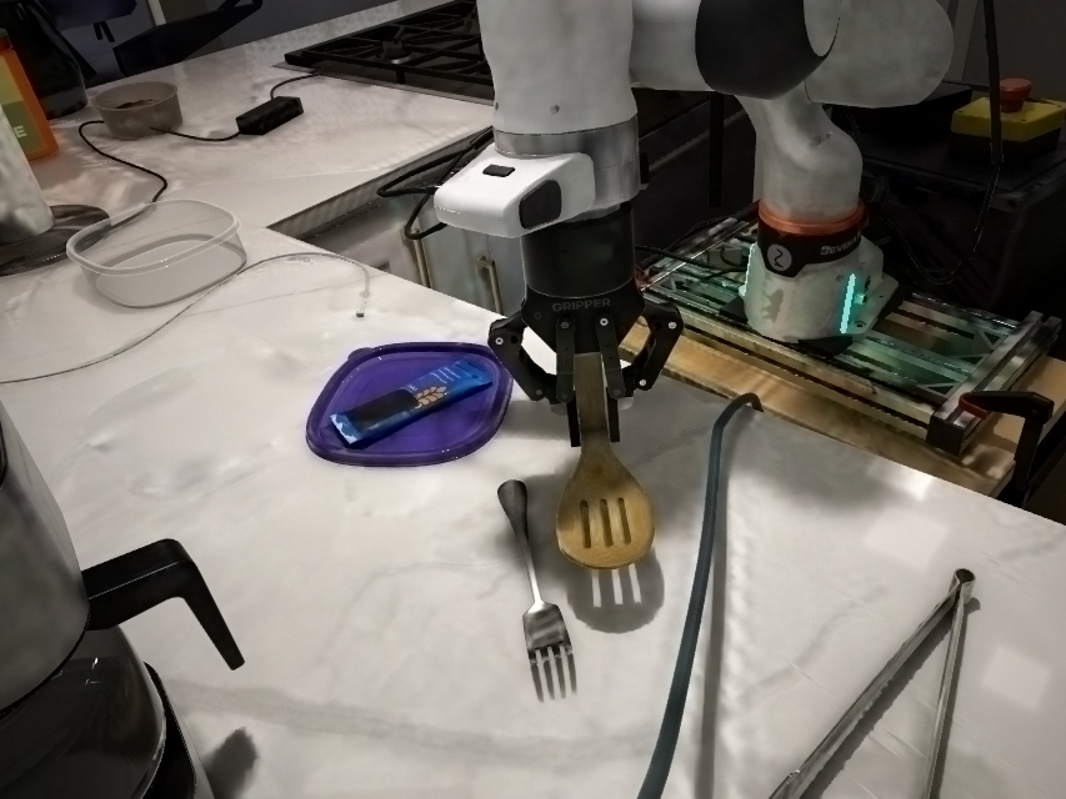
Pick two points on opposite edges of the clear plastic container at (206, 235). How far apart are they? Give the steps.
Real span ≈ 17.8 cm
Edges: (85, 278), (241, 226)
Span in the image = √((241 - 85)² + (278 - 226)²) = 164 px
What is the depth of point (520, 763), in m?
0.453
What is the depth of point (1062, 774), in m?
0.427
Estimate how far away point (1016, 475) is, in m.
0.901
